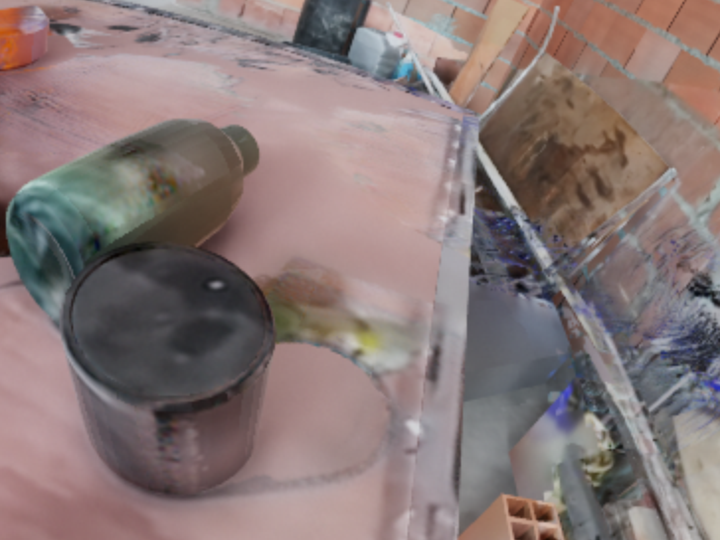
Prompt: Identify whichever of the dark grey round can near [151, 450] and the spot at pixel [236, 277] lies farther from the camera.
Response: spot at pixel [236, 277]

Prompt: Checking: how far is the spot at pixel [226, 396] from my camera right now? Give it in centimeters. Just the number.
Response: 12.8

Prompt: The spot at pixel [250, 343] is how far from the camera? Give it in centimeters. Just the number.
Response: 14.4

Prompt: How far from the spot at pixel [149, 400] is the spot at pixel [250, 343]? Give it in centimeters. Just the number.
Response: 3.5

